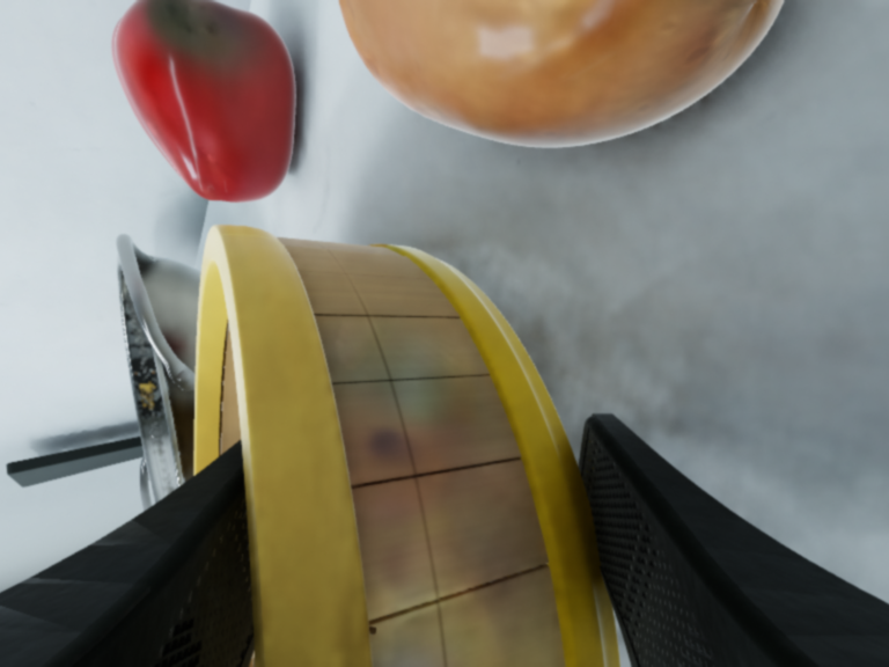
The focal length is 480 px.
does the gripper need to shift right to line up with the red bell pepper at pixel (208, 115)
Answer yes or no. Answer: no
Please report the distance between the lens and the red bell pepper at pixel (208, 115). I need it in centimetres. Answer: 21.3 cm
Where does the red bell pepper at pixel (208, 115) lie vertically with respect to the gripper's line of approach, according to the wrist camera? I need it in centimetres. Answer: 6.7 cm up
